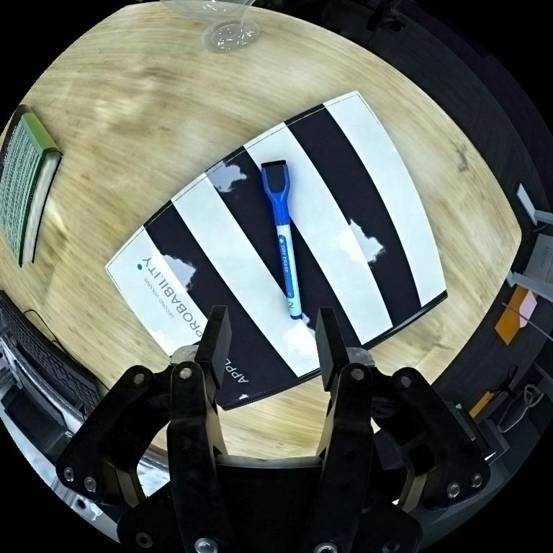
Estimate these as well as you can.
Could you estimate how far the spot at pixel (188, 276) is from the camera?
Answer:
About 16.8 cm
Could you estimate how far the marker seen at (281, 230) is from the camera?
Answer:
About 14.6 cm
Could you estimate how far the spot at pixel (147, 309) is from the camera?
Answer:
About 17.9 cm
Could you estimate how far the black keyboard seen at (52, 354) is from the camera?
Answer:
About 22.5 cm
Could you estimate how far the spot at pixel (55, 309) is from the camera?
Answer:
About 21.4 cm
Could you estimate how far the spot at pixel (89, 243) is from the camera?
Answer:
About 18.2 cm
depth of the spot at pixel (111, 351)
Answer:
About 23.0 cm
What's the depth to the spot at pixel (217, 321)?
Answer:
About 9.4 cm
